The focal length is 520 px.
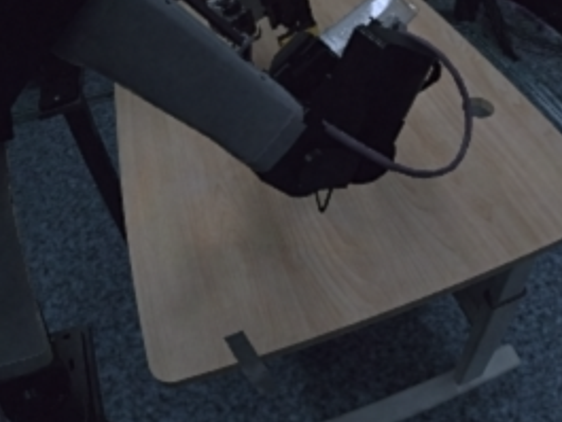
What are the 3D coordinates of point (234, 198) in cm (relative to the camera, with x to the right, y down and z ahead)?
(-5.8, -1.5, 64.0)

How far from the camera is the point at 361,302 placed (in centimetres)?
52.8

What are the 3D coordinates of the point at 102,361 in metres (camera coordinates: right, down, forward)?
(-0.433, 0.360, 1.170)

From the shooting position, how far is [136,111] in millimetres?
777

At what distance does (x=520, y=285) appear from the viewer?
712 mm

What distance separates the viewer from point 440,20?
873 mm

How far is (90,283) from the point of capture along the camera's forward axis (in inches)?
51.95

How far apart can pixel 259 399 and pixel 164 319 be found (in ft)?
2.02

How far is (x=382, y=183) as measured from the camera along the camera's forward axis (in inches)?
24.80

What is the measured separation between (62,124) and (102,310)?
83.1cm

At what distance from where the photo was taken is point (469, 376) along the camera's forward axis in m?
0.96

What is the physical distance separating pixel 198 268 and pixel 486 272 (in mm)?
318

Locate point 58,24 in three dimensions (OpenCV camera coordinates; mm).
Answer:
(-97, -76, 198)

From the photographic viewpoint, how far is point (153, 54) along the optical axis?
254 millimetres

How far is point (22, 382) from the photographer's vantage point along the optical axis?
341 mm
